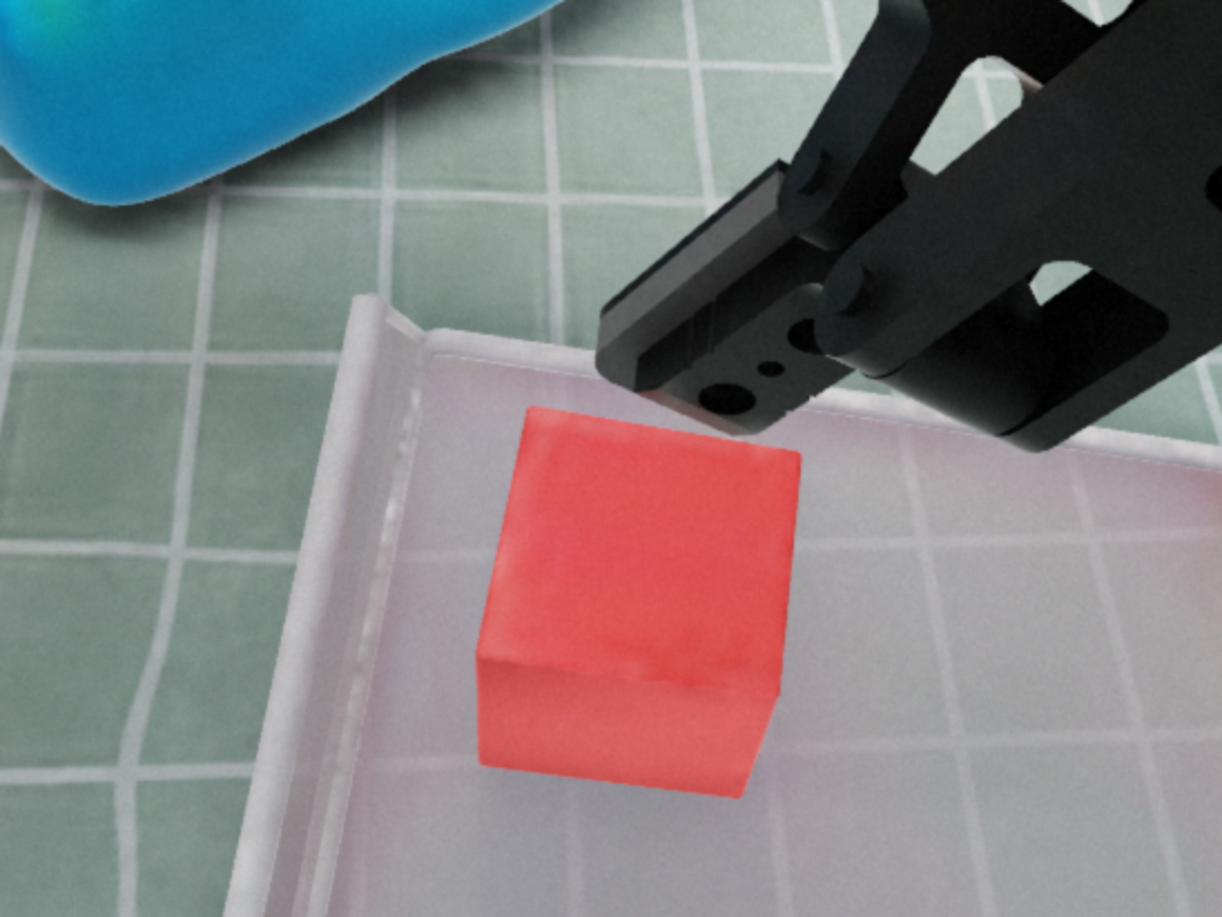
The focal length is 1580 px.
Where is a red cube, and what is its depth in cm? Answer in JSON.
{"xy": [616, 585], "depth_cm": 26.4}
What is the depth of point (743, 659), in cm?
26.0
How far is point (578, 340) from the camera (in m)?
0.353
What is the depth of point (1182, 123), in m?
0.113
